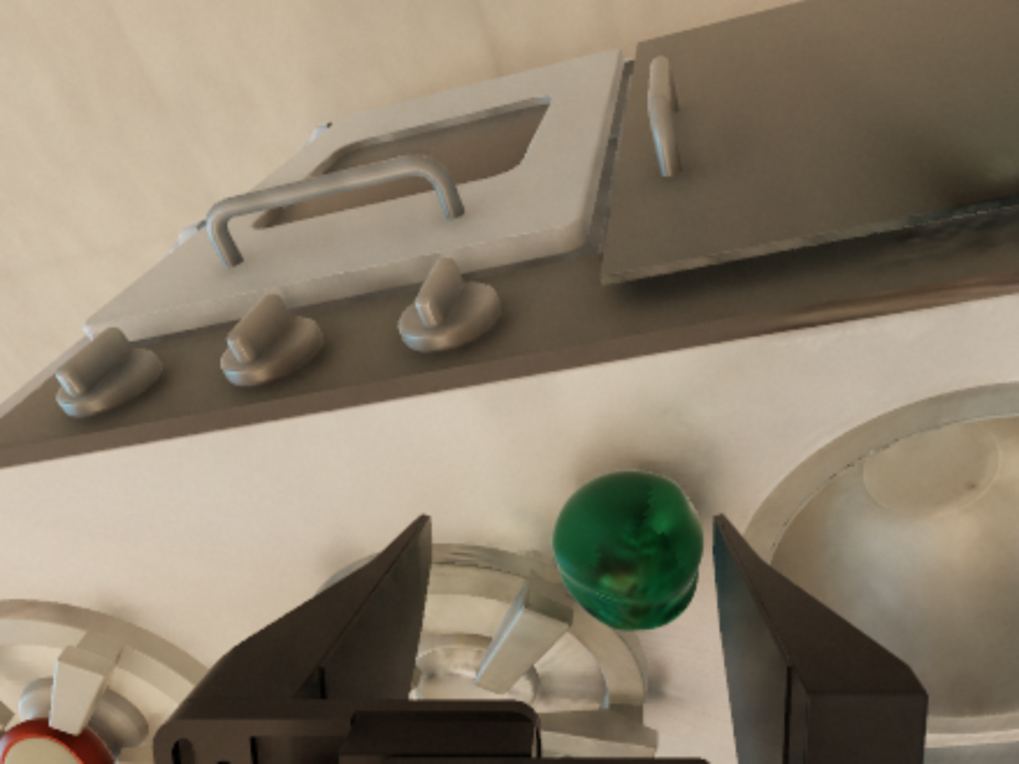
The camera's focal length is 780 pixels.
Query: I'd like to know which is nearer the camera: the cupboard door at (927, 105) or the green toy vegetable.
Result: That's the green toy vegetable.
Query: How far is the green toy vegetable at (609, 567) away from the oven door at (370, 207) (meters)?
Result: Somewhere around 0.253 metres.
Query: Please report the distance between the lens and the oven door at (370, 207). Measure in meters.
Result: Roughly 0.390 metres from the viewpoint.
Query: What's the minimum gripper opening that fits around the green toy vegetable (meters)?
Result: Around 0.042 metres, I'd say.
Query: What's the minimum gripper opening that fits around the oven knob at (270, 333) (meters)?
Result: Approximately 0.025 metres.
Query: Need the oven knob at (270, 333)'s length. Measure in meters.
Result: 0.036 metres end to end.
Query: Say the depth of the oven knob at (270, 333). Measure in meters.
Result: It's roughly 0.285 metres from the lens.
